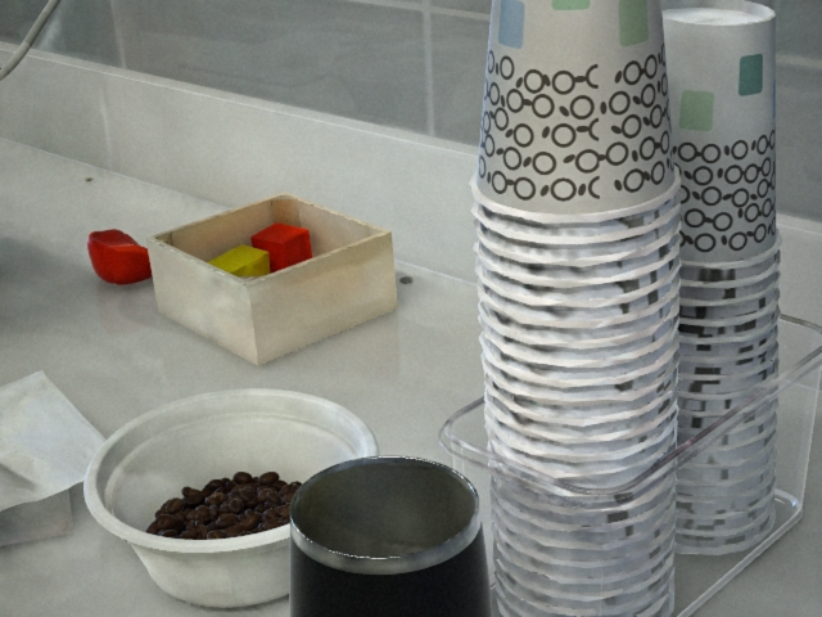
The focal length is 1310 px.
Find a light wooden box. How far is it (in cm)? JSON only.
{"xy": [280, 328], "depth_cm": 92.0}
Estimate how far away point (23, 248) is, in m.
1.146
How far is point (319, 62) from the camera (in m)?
1.091
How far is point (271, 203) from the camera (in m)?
1.044
